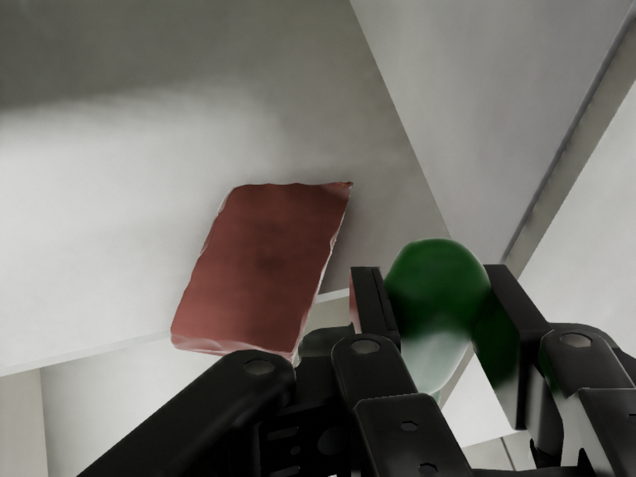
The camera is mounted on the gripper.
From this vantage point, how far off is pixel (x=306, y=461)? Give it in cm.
12 cm.
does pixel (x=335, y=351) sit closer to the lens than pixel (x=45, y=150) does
Yes.
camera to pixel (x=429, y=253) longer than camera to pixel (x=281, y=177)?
No.
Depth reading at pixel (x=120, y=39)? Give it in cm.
58 cm.
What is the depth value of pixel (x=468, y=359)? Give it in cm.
52 cm.
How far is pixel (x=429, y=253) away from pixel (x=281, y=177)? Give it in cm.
37 cm.
